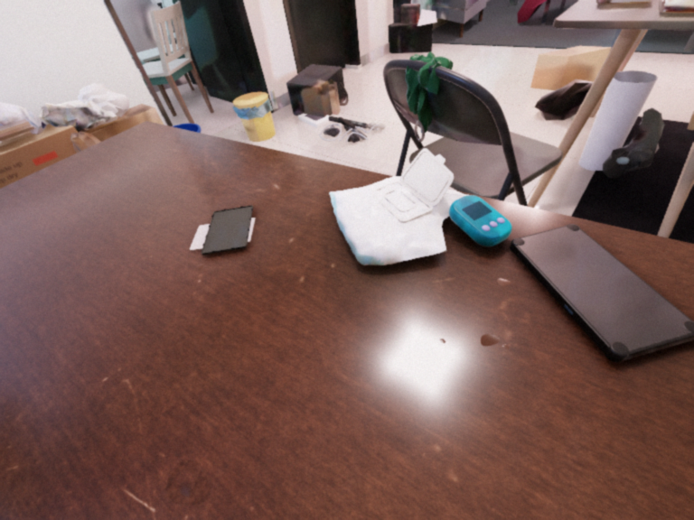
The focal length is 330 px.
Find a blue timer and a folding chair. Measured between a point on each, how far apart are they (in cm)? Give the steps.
Blue timer: at (493, 230), depth ~ 37.3 cm
Folding chair: at (473, 164), depth ~ 106.1 cm
Gap in the image plane ~ 36.5 cm
Depth gap = 106.1 - 37.3 = 68.8 cm
Straight-line distance = sqrt(gap in the image plane**2 + depth gap**2) = sqrt(36.5**2 + 68.8**2) = 77.9 cm
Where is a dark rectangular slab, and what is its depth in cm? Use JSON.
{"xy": [235, 227], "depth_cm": 47.5}
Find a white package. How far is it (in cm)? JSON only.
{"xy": [401, 235], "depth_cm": 38.5}
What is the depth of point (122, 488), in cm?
25.6
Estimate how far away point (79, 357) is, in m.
0.35
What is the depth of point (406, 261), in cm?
39.1
